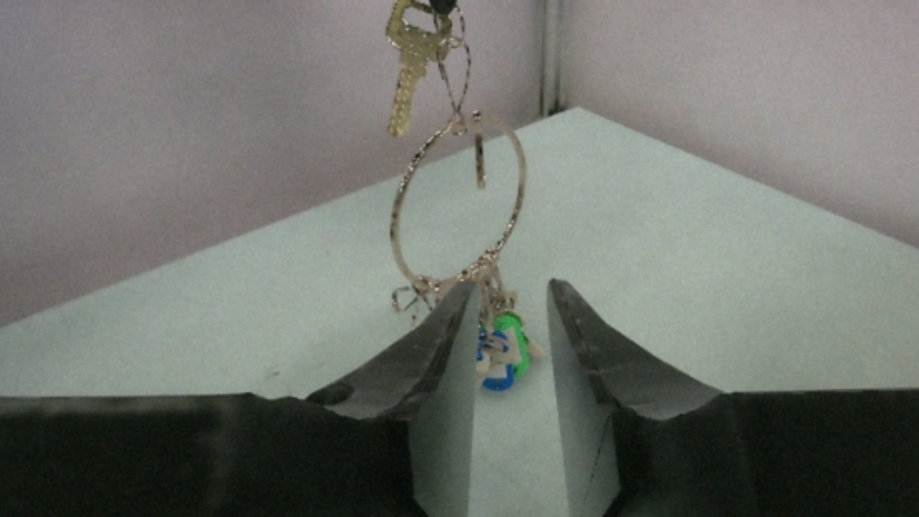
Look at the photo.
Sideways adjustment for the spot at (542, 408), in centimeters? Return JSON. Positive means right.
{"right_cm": 1.7}
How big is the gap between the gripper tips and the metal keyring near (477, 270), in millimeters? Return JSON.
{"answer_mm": 133}
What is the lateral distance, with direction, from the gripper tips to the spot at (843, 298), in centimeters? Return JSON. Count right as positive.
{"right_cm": 24.7}
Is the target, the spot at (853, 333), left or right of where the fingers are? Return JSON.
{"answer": "right"}
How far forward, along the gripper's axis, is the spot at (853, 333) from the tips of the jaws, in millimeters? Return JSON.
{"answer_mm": 93}
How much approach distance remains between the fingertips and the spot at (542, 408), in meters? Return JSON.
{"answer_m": 0.036}
